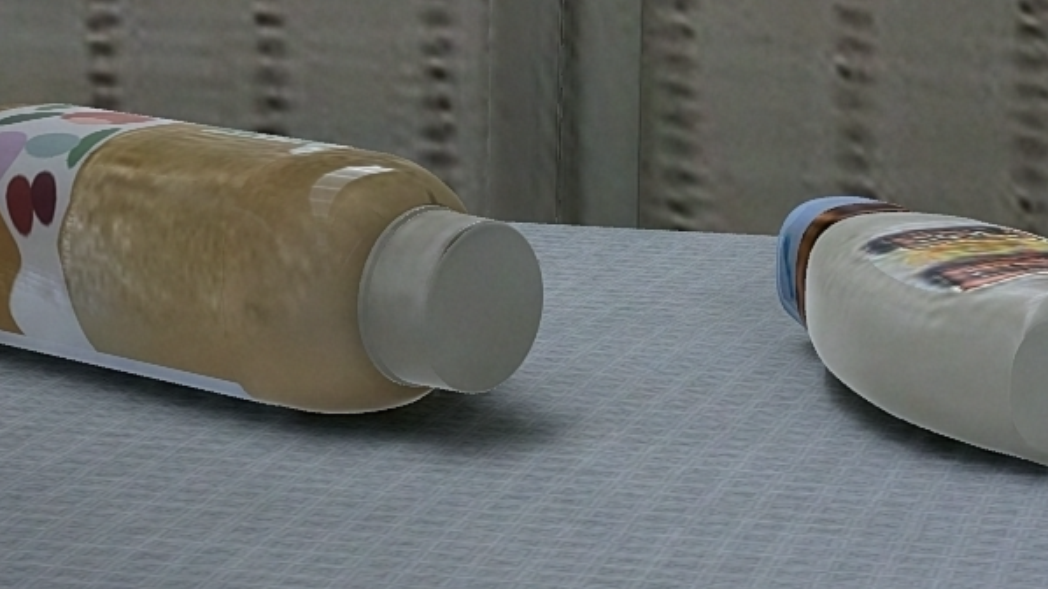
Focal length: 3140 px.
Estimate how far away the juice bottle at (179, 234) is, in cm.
77.9
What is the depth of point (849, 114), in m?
1.143
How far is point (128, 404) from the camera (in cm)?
74.8
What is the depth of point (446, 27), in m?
1.138
